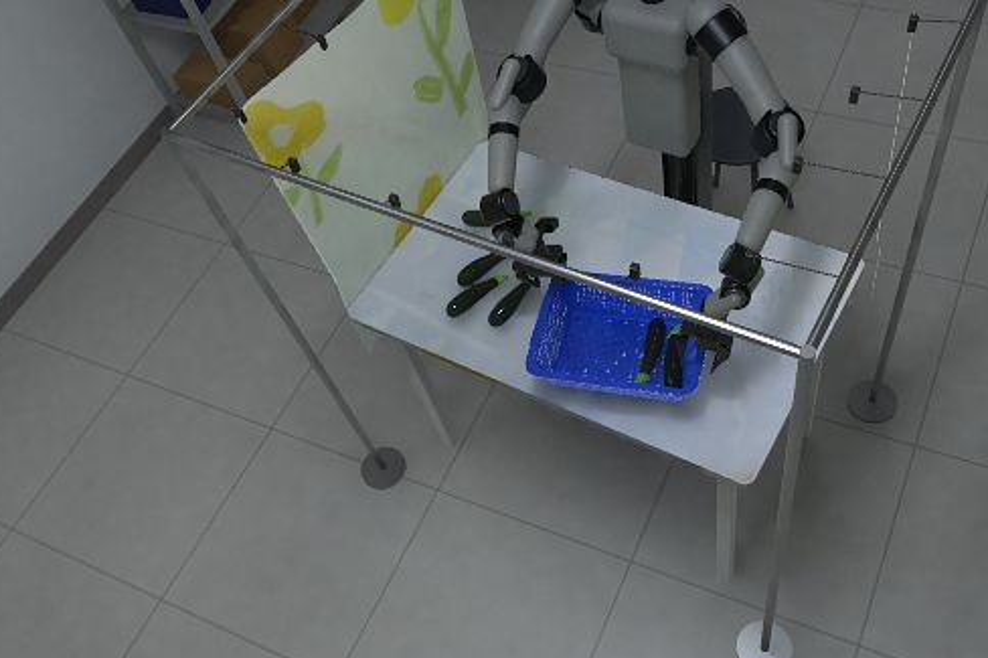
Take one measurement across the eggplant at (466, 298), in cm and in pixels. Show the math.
True size ≈ 15.5 cm
Edges: (447, 314), (497, 275)
Apparent size = √((497 − 447)² + (314 − 275)²) = 63 px
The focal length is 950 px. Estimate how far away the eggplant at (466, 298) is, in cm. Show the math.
Depth = focal length × true size / apparent size = 950 × 15.5 / 63 = 233.7 cm
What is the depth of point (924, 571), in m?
2.468
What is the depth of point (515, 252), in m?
1.453
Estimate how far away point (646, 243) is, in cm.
226.2
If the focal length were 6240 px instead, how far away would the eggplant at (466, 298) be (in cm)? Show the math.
Depth = focal length × true size / apparent size = 6240 × 15.5 / 63 = 1535.2 cm
